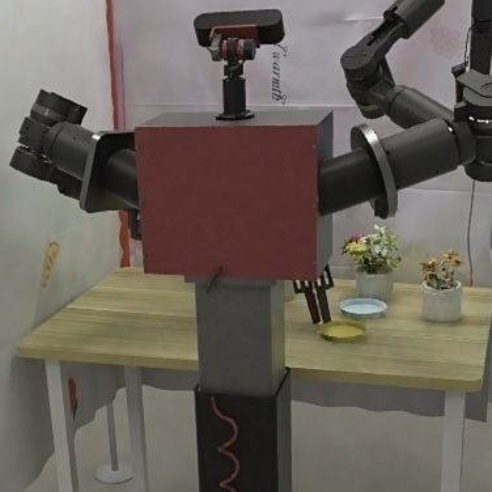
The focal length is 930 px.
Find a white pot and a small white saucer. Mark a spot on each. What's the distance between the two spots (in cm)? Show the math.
White pot: pixel (448, 301), depth ≈ 207.9 cm
Small white saucer: pixel (367, 305), depth ≈ 223.4 cm
Difference across the image ≈ 14.3 cm
Depth difference = 223.4 − 207.9 = 15.5 cm
Distance = √(difference across the image² + depth difference²) = √(14.3² + 15.5²) = 21.1 cm
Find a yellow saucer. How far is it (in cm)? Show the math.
Pixel: (331, 327)
Edges: (317, 331), (366, 331)
Size in the image = 366 − 317 = 49 px
Actual size ≈ 10.6 cm
Distance = focal length × actual size / size in the image = 930 × 10.6 / 49 = 201.2 cm
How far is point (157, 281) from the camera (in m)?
2.531
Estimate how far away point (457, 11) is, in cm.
217.3
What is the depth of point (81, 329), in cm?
222.4
